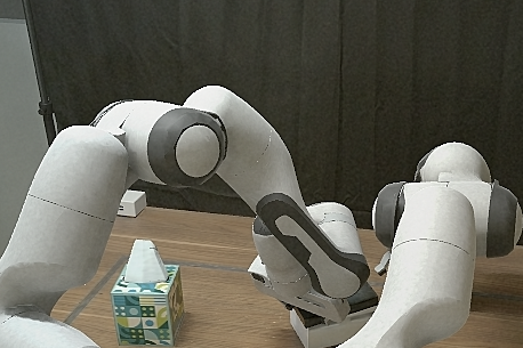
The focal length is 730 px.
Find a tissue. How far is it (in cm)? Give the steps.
Pixel: (143, 256)
Opposite edges: (146, 241), (146, 282)
Size in the image = 282 − 241 = 41 px
Real size ≈ 8.3 cm
Distance from the camera = focal length × real size ÷ size in the image = 730 × 8.3 ÷ 41 = 147.8 cm
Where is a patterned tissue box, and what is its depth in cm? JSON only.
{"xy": [144, 321], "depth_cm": 145.2}
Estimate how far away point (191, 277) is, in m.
1.72
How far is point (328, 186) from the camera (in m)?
1.90
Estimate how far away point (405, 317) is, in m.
0.86
